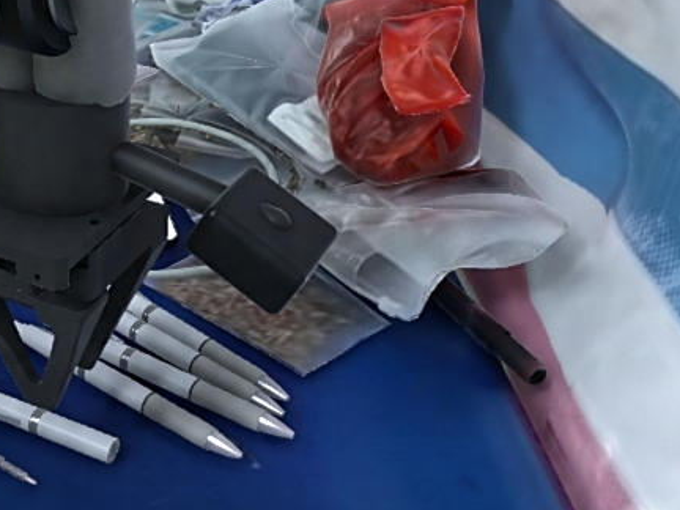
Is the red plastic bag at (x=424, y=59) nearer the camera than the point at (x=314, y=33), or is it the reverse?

red plastic bag at (x=424, y=59)

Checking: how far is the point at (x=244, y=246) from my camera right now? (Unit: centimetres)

35.4

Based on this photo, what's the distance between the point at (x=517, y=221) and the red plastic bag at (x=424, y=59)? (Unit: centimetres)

9.9

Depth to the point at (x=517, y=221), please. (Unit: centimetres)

57.9

